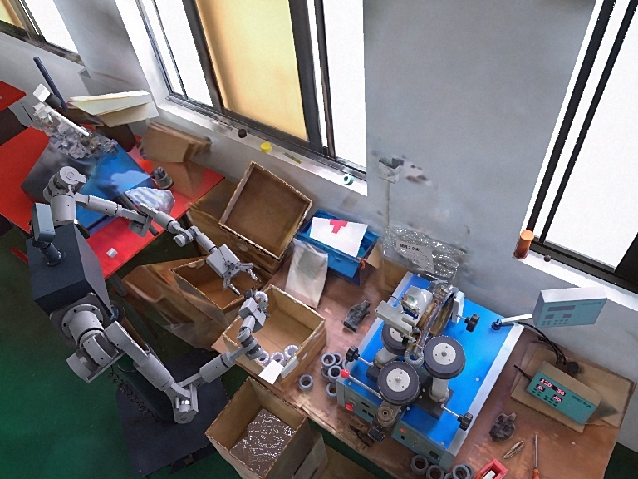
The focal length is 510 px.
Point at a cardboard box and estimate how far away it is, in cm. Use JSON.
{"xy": [242, 401], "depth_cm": 220.3}
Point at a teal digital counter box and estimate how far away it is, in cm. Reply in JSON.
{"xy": [573, 397], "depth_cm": 189.5}
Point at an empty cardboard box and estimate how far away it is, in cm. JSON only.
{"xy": [272, 217], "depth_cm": 245.1}
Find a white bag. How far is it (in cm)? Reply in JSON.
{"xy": [299, 277], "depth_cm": 237.0}
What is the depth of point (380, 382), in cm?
167.3
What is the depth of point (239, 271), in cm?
202.0
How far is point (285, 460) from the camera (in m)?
2.021
